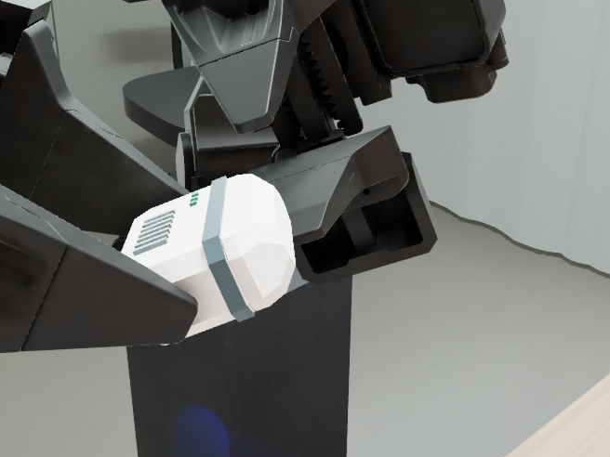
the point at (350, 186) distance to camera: 330 mm
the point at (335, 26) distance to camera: 357 mm
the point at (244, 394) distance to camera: 730 mm
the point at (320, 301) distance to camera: 758 mm
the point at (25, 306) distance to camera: 200 mm
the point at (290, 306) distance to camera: 733 mm
